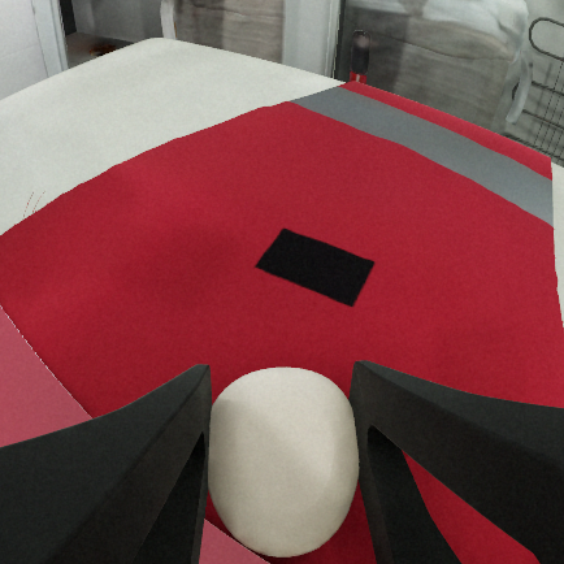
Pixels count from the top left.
> How much farther off is pixel (273, 120) than pixel (144, 354)?
9.9 cm.
> How much farther off is pixel (272, 199) than pixel (515, 291)?
2.9 cm.
> From the camera's point of view, which is nearer: pixel (452, 333) or pixel (343, 243)?
It looks like pixel (452, 333) is nearer.
> How far away from the viewer does pixel (355, 290) sit?
14.6 cm, roughly.
> What's the spatial distance between pixel (515, 291) and pixel (272, 199)?
11.7 cm or so.
